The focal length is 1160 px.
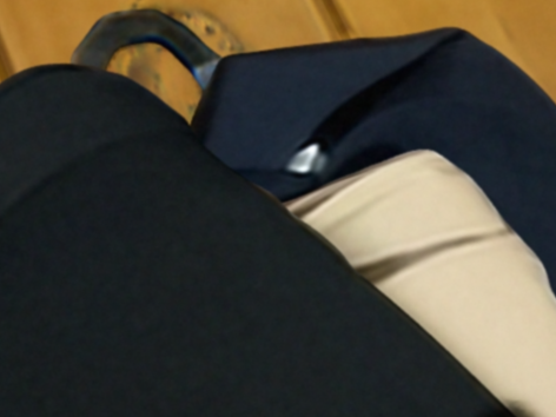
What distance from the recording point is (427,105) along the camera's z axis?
0.296m

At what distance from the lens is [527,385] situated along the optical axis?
22.8cm

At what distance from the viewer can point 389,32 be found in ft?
1.153

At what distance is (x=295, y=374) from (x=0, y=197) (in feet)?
0.246

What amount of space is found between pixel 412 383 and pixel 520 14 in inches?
6.64

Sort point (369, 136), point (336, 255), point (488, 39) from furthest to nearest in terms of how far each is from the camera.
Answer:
point (488, 39) → point (369, 136) → point (336, 255)

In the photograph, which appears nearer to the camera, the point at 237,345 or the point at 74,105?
the point at 237,345

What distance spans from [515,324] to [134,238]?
0.261 feet

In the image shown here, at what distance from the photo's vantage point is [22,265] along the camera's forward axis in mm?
236

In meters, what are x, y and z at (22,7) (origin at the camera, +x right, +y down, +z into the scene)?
(-0.080, -0.063, 0.364)

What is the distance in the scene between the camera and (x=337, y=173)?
0.289 metres

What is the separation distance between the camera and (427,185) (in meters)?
0.254

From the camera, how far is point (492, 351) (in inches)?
9.10

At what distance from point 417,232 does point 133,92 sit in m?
0.074

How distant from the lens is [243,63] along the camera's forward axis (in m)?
0.338

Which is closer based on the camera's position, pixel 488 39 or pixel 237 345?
pixel 237 345

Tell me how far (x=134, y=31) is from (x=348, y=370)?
0.172 meters

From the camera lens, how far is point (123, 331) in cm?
22.3

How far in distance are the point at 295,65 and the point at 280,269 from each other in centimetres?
10.8

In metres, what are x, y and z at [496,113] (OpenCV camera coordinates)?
(0.057, -0.025, 0.301)

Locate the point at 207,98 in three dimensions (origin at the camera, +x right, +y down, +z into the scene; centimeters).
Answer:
(-2.0, -3.2, 33.3)

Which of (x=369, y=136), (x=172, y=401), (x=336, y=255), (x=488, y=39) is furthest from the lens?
(x=488, y=39)

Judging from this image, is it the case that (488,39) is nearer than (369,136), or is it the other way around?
(369,136)
